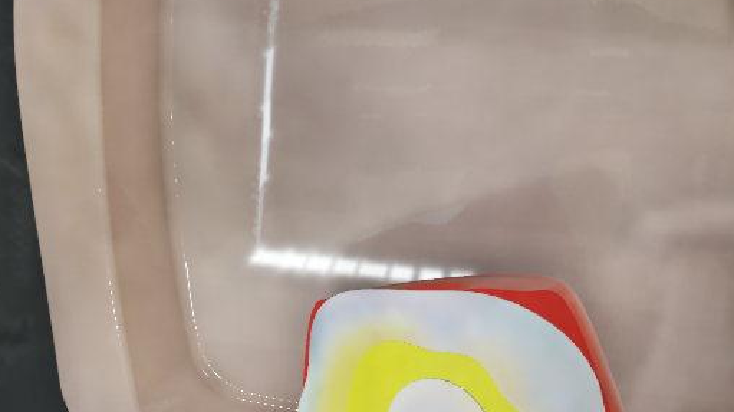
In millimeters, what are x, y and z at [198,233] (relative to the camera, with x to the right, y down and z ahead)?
(-29, 5, 154)

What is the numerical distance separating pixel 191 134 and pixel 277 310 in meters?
0.034

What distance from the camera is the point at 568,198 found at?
0.143 meters

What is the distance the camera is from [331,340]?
13.9 cm

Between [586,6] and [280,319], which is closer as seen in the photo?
[586,6]

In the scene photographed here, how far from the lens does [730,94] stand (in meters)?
0.135

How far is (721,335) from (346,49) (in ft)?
0.263

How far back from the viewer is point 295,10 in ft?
0.461

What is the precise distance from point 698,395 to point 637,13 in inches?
2.66

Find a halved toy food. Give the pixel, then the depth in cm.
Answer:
(477, 376), 12.6 cm

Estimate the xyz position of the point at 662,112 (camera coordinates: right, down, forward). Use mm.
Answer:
(47, -15, 137)

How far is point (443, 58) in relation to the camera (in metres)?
0.140

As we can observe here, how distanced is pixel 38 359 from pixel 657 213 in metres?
0.117

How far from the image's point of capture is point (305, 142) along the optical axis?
0.147m

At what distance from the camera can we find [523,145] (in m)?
0.142

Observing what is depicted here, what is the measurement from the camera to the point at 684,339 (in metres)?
0.148

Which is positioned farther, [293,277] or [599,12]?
[293,277]
